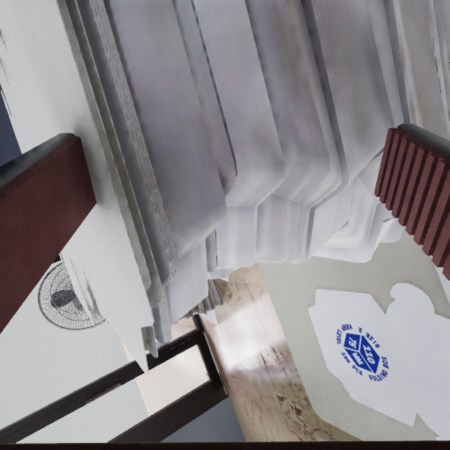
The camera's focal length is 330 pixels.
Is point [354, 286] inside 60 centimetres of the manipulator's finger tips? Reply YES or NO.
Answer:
YES
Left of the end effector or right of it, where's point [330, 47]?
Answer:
Right
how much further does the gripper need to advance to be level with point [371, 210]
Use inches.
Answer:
1.7 inches
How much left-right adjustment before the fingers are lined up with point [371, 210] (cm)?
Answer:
7.0 centimetres right
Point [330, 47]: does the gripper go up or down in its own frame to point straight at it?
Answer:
Up
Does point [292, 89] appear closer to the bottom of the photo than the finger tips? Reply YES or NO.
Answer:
NO
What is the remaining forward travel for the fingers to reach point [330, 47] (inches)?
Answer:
0.9 inches
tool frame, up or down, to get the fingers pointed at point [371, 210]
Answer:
Down
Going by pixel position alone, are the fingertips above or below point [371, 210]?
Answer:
Above
